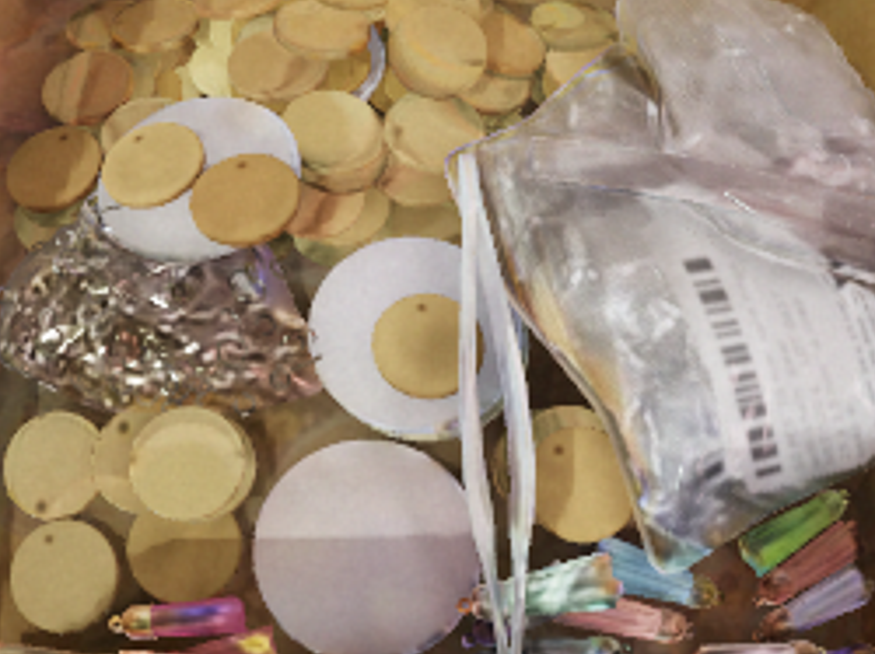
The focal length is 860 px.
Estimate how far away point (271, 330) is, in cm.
19.8
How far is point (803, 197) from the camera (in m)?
0.16
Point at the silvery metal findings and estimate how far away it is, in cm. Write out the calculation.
Pixel: (211, 320)
Opposite edges: (112, 357), (303, 319)
Span in the image = √((303 − 112)² + (357 − 319)²) = 195 px
Physical span ≈ 4.6 cm
Depth = focal length × physical span / span in the image = 860 × 4.6 / 195 = 20.3 cm
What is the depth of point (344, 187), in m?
0.20
